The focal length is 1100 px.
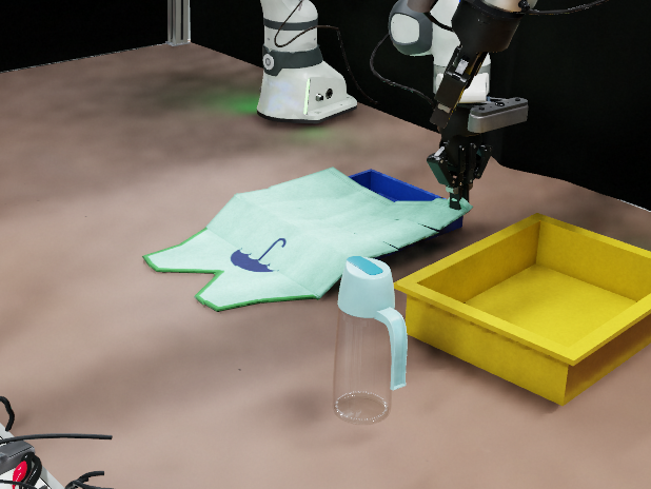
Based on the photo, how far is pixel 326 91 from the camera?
7.725ft

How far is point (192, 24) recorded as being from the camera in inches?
114.87

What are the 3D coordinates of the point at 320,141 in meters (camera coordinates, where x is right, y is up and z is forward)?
(-0.010, 0.211, 2.262)

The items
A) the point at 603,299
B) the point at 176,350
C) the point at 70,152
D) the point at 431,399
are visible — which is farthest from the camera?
the point at 70,152

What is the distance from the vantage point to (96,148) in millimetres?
2194

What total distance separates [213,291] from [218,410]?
0.309 m

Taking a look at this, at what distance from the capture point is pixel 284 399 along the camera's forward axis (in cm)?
139.0

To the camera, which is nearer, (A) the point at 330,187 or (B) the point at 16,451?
(B) the point at 16,451

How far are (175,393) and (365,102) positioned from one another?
1237 millimetres

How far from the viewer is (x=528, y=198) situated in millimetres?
2014

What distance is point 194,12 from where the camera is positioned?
9.500ft

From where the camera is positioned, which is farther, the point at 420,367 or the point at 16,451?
the point at 420,367

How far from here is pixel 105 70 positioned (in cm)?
268.8

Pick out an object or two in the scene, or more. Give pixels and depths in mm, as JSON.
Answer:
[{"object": "shirt", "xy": [310, 238], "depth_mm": 1721}, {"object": "clear container", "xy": [369, 351], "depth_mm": 1296}, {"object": "tub", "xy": [543, 288], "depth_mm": 1679}]

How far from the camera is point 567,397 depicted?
1.394 metres

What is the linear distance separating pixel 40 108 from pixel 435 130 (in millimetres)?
861

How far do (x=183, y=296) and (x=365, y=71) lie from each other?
0.994m

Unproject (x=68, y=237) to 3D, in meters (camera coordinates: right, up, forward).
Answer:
(-0.421, 0.011, 1.810)
